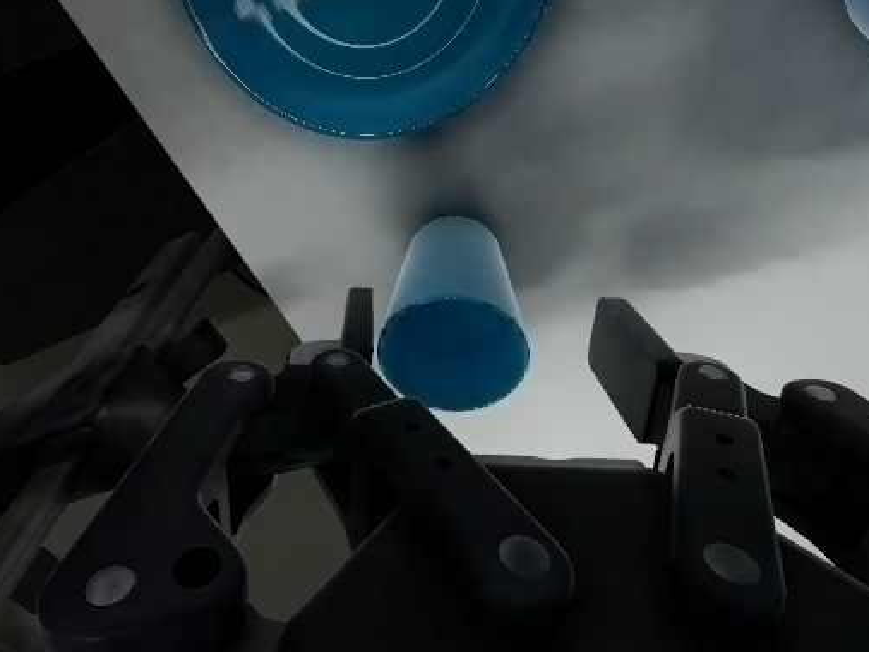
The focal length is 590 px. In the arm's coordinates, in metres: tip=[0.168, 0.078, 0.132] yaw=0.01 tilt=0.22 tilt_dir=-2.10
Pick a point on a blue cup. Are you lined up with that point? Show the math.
Blue cup: pixel (425, 357)
Going straight down, the gripper lands at: (477, 253)
Offset right in the picture ≈ -0.014 m
Offset up in the picture ≈ -0.020 m
Picture right, in the arm's axes = (cos(yaw), sin(yaw)) = (cos(0.01), sin(0.01)) = (1.000, 0.010)
Picture up, in the arm's axes = (-sin(yaw), cos(yaw)) = (-0.010, 1.000)
Move = offset right · picture right + offset up · picture up = -0.014 · (1.000, 0.010) + (-0.020) · (-0.010, 1.000) = (-0.014, -0.020) m
Target = tip + move = (0.168, 0.078) + (-0.014, -0.020) = (0.154, 0.058) m
Distance to move = √((-0.014)² + (-0.020)²) = 0.024 m
Lined up (within 0.02 m)? 0.024 ≥ 0.02, so no
